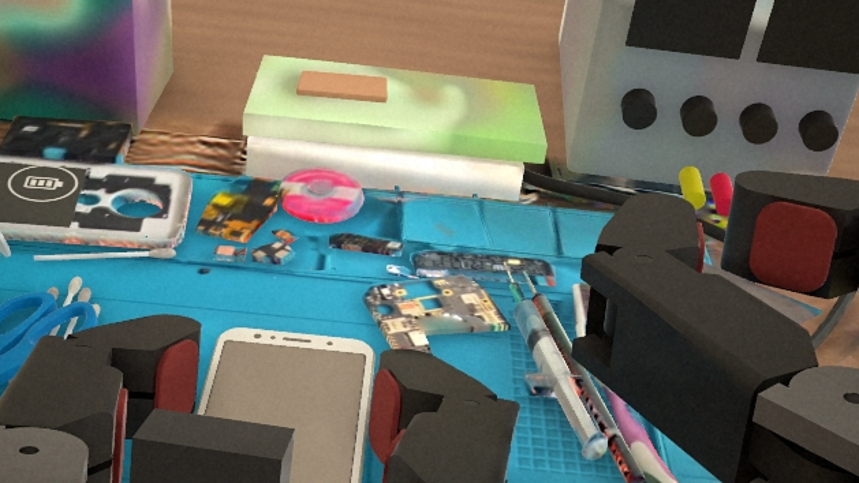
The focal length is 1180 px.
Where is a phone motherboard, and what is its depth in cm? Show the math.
Position in the image: (458, 306)
Edge pixels: (375, 321), (498, 309)
Span in pixels = sqrt((498 - 375)**2 + (321 - 309)**2) = 124 px
True span ~ 6.4 cm
Distance from the camera = focal length * true span / span in pixels = 1180 * 6.4 / 124 = 60.9 cm
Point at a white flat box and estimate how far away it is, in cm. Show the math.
Position in the image: (504, 180)
Edge pixels: (247, 156), (521, 181)
Span in pixels = sqrt((521 - 247)**2 + (181 - 156)**2) = 275 px
True span ~ 16.0 cm
Distance from the camera = focal length * true span / span in pixels = 1180 * 16.0 / 275 = 68.7 cm
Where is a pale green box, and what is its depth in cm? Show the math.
Position in the image: (489, 118)
Edge pixels: (249, 94), (541, 122)
Span in pixels = sqrt((541 - 249)**2 + (122 - 94)**2) = 293 px
True span ~ 17.2 cm
Distance from the camera = focal length * true span / span in pixels = 1180 * 17.2 / 293 = 69.3 cm
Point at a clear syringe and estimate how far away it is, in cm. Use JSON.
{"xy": [540, 336], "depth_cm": 56.4}
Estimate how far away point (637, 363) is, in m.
0.38
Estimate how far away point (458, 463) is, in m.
0.38
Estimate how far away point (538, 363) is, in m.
0.56
